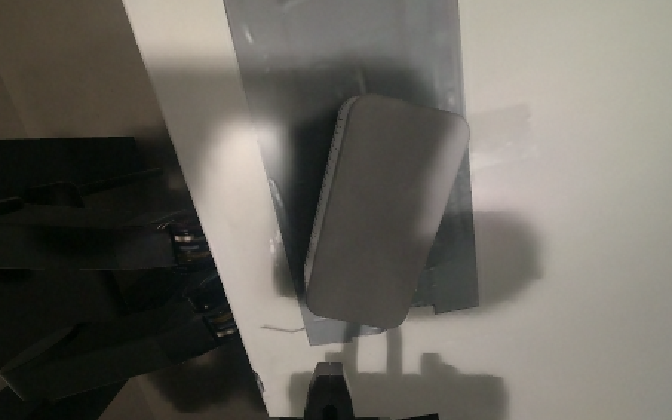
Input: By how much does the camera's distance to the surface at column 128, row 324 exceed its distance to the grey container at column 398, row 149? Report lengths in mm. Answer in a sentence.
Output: The surface at column 128, row 324 sits 405 mm further back.
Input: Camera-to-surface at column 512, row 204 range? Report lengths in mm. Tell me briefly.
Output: 259 mm.
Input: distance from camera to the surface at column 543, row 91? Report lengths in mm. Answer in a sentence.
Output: It's 235 mm away.
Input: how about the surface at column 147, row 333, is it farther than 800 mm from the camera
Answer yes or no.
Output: No
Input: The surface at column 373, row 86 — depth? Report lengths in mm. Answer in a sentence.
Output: I'd estimate 226 mm.
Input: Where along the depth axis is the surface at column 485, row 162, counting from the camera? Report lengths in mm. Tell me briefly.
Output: About 248 mm from the camera.
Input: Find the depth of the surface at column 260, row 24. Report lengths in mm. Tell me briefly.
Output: About 210 mm from the camera.
